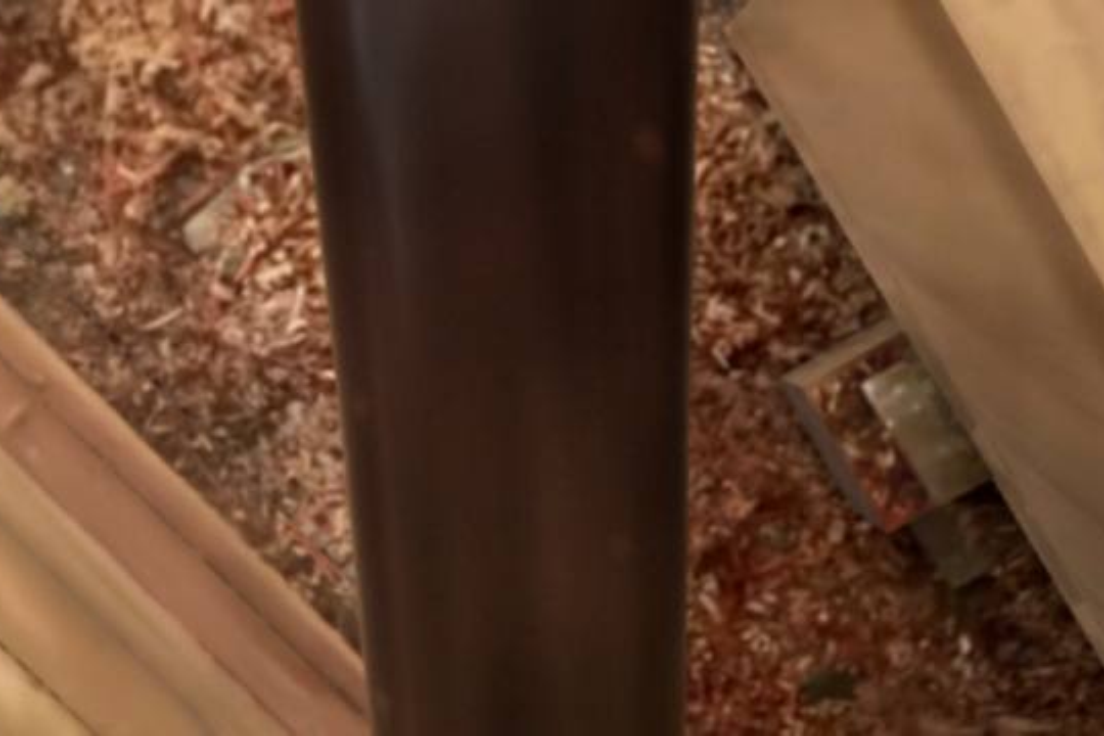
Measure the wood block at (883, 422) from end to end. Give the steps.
Actual span ≈ 8.2 cm
Edges: (839, 343), (932, 509)
Span in pixels = √((932 - 839)² + (509 - 343)²) = 190 px
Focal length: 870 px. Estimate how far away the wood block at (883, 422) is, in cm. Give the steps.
Distance from the camera = focal length × actual span / span in pixels = 870 × 8.2 / 190 = 37.5 cm
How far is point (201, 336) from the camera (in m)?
0.43
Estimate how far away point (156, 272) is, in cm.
42.2
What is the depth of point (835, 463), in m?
0.40
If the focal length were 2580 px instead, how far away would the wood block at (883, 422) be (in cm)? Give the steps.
Distance from the camera = focal length × actual span / span in pixels = 2580 × 8.2 / 190 = 111.3 cm
